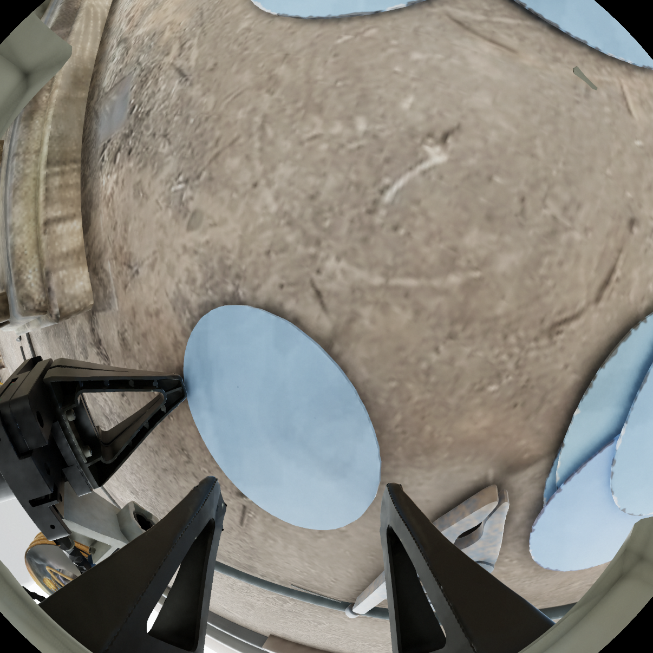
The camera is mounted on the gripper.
### How far does the camera sit from point (x=165, y=117)?
[A] 4.5 in [B] 15.4 in [C] 8.3 in
[A]

### How far does the camera sit from the light blue round metal disc @ (x=300, y=426)?
[A] 7.0 in [B] 2.5 in [C] 4.2 in
[C]

### How far does the camera sit from point (x=243, y=10)?
[A] 2.3 in [B] 3.2 in
[B]

### How far does the camera sit from point (x=597, y=306)?
[A] 6.1 in [B] 1.4 in [C] 2.9 in [D] 0.7 in
[C]

### How far does the camera sit from point (x=566, y=420)?
[A] 6.0 in [B] 3.4 in
[B]

